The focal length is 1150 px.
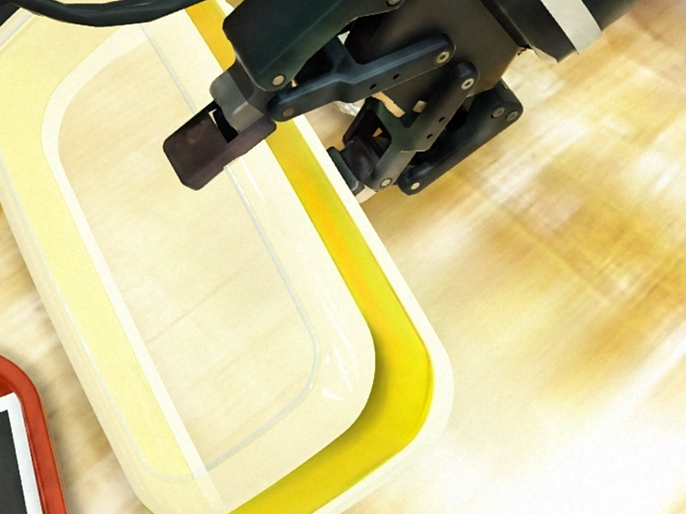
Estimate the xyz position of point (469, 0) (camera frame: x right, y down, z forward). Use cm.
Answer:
(4.2, -8.6, 38.7)

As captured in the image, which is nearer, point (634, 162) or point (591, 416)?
point (591, 416)

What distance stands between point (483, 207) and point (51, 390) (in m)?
0.211

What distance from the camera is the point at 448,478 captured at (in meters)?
0.464

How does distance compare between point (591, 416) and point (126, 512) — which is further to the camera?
point (591, 416)

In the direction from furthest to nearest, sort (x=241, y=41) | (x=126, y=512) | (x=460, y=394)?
(x=460, y=394), (x=126, y=512), (x=241, y=41)

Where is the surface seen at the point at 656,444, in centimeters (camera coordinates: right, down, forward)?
(13.0, 7.8, 48.1)

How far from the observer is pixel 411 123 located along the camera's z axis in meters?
0.439

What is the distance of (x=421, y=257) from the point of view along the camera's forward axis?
519 mm

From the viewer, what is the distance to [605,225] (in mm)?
538

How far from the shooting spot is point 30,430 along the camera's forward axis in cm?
44.4

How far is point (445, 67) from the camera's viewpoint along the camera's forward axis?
0.413 m

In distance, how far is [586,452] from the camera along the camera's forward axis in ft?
1.560

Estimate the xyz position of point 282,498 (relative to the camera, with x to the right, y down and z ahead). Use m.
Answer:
(-0.020, 0.081, 0.385)

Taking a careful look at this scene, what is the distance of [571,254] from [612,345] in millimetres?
48

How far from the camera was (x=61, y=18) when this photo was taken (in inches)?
12.99

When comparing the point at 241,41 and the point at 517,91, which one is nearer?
the point at 241,41

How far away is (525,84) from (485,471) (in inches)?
8.25

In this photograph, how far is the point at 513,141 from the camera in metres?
0.560

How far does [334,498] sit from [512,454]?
97mm

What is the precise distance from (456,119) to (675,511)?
7.15 inches

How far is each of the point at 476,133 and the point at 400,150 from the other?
0.039 metres

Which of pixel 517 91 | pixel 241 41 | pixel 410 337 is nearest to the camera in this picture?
pixel 241 41
